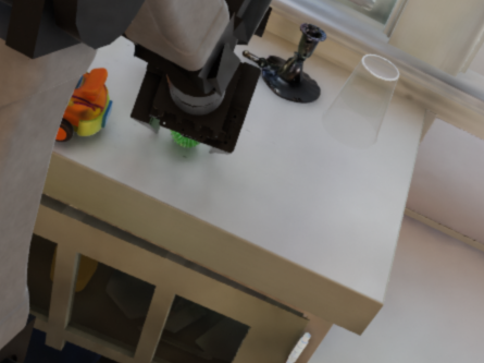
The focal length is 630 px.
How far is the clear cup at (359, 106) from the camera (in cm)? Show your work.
Actual span ≈ 12.7 cm
Edge pixels: (341, 143), (384, 59)
Span in the image = sqrt((384 - 341)^2 + (143 - 59)^2) = 94 px
Distance = focal length * actual span / span in the image = 630 * 12.7 / 94 = 85.1 cm
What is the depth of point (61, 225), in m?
0.769
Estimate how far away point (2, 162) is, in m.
0.282
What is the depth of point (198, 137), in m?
0.663
